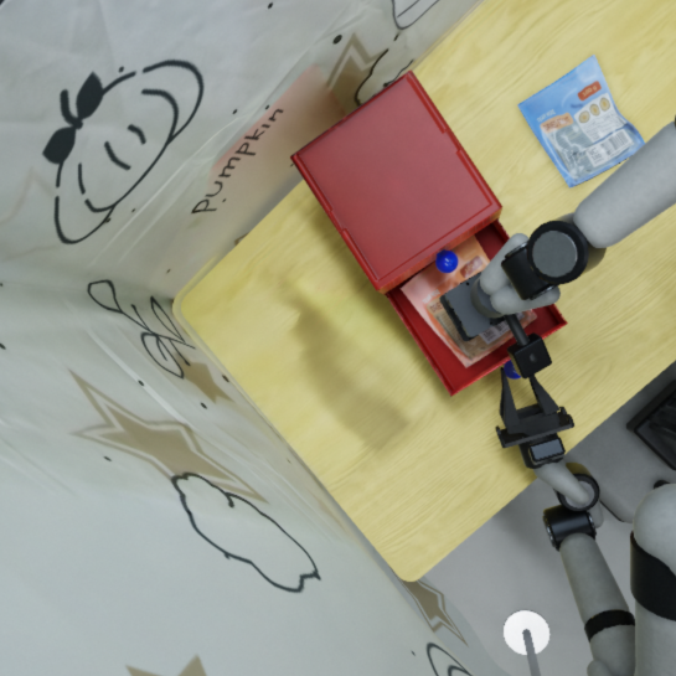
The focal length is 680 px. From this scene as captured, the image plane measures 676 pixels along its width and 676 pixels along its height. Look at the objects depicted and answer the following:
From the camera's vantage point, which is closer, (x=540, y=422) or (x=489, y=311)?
(x=489, y=311)

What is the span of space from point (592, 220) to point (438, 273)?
1.223 ft

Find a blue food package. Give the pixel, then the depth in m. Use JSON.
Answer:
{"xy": [579, 117], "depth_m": 1.037}

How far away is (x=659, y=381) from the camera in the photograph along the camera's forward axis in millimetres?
1532

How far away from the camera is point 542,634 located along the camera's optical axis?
176.2 centimetres

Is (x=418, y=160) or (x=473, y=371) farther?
(x=473, y=371)

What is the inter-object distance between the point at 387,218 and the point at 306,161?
0.13m

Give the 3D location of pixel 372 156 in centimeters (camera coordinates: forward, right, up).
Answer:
(88.3, 4.5, 23.3)

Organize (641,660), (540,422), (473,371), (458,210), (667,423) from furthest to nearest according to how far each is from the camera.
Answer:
(667,423) → (473,371) → (540,422) → (458,210) → (641,660)

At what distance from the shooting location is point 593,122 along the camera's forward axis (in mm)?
1032

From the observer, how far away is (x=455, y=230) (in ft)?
2.83

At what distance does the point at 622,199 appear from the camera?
0.62 m

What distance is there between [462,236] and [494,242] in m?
0.13

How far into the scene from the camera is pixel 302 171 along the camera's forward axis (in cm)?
89.8

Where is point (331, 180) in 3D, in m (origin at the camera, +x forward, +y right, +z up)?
(0.893, -0.008, 0.205)

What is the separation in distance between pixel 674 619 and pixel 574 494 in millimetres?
318

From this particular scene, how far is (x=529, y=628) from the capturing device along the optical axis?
5.801 feet

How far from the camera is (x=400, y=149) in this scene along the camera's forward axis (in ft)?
2.88
